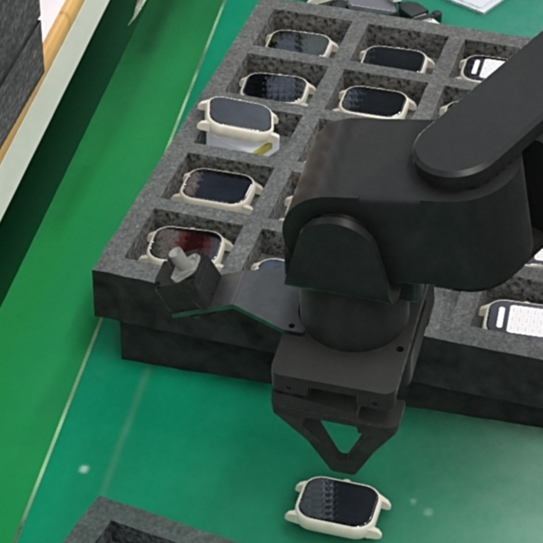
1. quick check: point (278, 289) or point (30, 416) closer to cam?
point (278, 289)
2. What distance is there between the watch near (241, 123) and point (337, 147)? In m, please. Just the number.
0.37
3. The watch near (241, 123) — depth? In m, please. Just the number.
1.27
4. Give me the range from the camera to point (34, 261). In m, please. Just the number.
1.28
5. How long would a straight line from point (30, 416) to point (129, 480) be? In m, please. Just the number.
0.09
